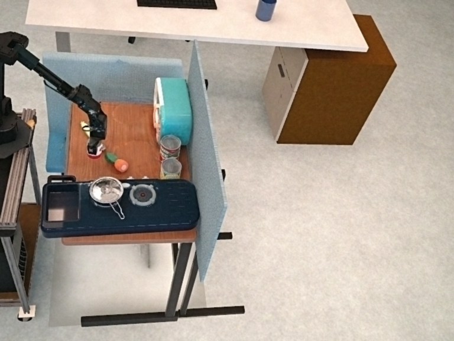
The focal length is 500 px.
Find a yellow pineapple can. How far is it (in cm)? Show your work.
Position in the image: (168, 170)
Edge pixels: (160, 168), (181, 168)
Size in the image = 181 - 160 = 21 px
Actual size ≈ 6.8 cm
Distance from the camera = focal length * actual size / size in the image = 500 * 6.8 / 21 = 161.9 cm
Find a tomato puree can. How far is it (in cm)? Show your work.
Position in the image: (173, 151)
Edge pixels: (160, 148), (179, 149)
Size in the image = sqrt((179 - 160)^2 + (149 - 148)^2) = 19 px
Actual size ≈ 6.4 cm
Distance from the camera = focal length * actual size / size in the image = 500 * 6.4 / 19 = 168.4 cm
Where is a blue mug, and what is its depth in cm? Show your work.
Position in the image: (268, 7)
Edge pixels: (257, 7), (273, 11)
Size in the image = sqrt((273 - 257)^2 + (11 - 7)^2) = 16 px
Actual size ≈ 7.7 cm
Distance from the camera = focal length * actual size / size in the image = 500 * 7.7 / 16 = 240.6 cm
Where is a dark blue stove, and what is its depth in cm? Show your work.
Position in the image: (162, 206)
Edge pixels: (41, 206), (199, 206)
Size in the image = 199 - 41 = 158 px
Actual size ≈ 46.8 cm
Distance from the camera = focal length * actual size / size in the image = 500 * 46.8 / 158 = 148.1 cm
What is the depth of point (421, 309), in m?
2.332
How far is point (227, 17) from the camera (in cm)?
226.8
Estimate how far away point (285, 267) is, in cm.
233.8
